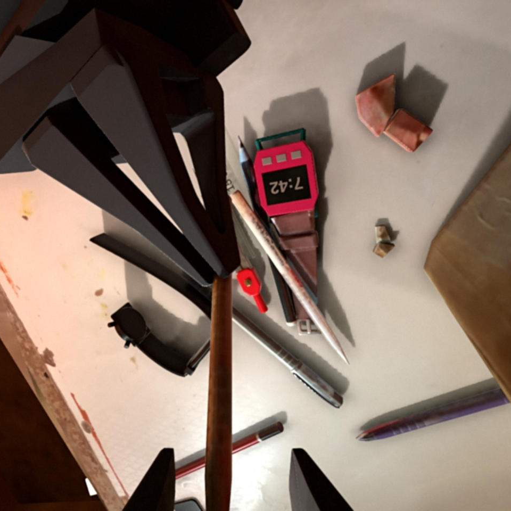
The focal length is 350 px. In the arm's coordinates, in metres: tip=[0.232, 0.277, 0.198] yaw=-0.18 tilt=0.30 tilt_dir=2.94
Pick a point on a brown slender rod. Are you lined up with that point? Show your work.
Brown slender rod: at (223, 426)
Where the gripper would land: (293, 265)
Offset right in the picture ≈ -0.004 m
Offset up in the picture ≈ 0.007 m, ignoring height (the point only appears below the landing spot because of the viewpoint)
Picture right, in the arm's axes = (cos(yaw), sin(yaw)) = (cos(-0.18), sin(-0.18)) = (0.984, -0.179)
Picture up, in the arm's axes = (-sin(yaw), cos(yaw)) = (0.179, 0.984)
Move = offset right × picture right + offset up × picture up = -0.004 × (0.984, -0.179) + 0.007 × (0.179, 0.984) = (-0.003, 0.008) m
Target = tip + move = (0.232, 0.277) + (-0.003, 0.008) = (0.229, 0.285) m
Length of the move = √((-0.003)² + 0.008²) = 0.009 m
Lined up (within 0.02 m)? 0.009 < 0.02, so yes
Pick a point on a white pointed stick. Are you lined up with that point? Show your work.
White pointed stick: at (241, 204)
Where the gripper would land: (293, 265)
Offset right in the picture ≈ -0.035 m
Offset up in the picture ≈ 0.042 m
Picture right, in the arm's axes = (cos(yaw), sin(yaw)) = (cos(-0.18), sin(-0.18)) = (0.984, -0.179)
Picture up, in the arm's axes = (-sin(yaw), cos(yaw)) = (0.179, 0.984)
Move = offset right × picture right + offset up × picture up = -0.035 × (0.984, -0.179) + 0.042 × (0.179, 0.984) = (-0.027, 0.048) m
Target = tip + move = (0.232, 0.277) + (-0.027, 0.048) = (0.205, 0.325) m
Length of the move = √((-0.027)² + 0.048²) = 0.055 m
Lined up (within 0.02 m)? 0.055 ≥ 0.02, so no
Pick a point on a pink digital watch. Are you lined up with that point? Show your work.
Pink digital watch: at (278, 172)
Where the gripper would land: (293, 265)
Offset right in the picture ≈ -0.013 m
Offset up in the picture ≈ 0.063 m
Picture right, in the arm's axes = (cos(yaw), sin(yaw)) = (cos(-0.18), sin(-0.18)) = (0.984, -0.179)
Picture up, in the arm's axes = (-sin(yaw), cos(yaw)) = (0.179, 0.984)
Move = offset right × picture right + offset up × picture up = -0.013 × (0.984, -0.179) + 0.063 × (0.179, 0.984) = (-0.002, 0.064) m
Target = tip + move = (0.232, 0.277) + (-0.002, 0.064) = (0.230, 0.341) m
Length of the move = √((-0.002)² + 0.064²) = 0.064 m
Lined up (within 0.02 m)? 0.064 ≥ 0.02, so no
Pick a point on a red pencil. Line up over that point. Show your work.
Red pencil: at (249, 442)
Where the gripper would land: (293, 265)
Offset right in the picture ≈ -0.026 m
Offset up in the picture ≈ -0.164 m
Picture right, in the arm's axes = (cos(yaw), sin(yaw)) = (cos(-0.18), sin(-0.18)) = (0.984, -0.179)
Picture up, in the arm's axes = (-sin(yaw), cos(yaw)) = (0.179, 0.984)
Move = offset right × picture right + offset up × picture up = -0.026 × (0.984, -0.179) + (-0.164) × (0.179, 0.984) = (-0.055, -0.157) m
Target = tip + move = (0.232, 0.277) + (-0.055, -0.157) = (0.177, 0.120) m
Length of the move = √((-0.055)² + (-0.157)²) = 0.166 m
Lined up before moving (within 0.02 m)? 0.166 ≥ 0.02, so no
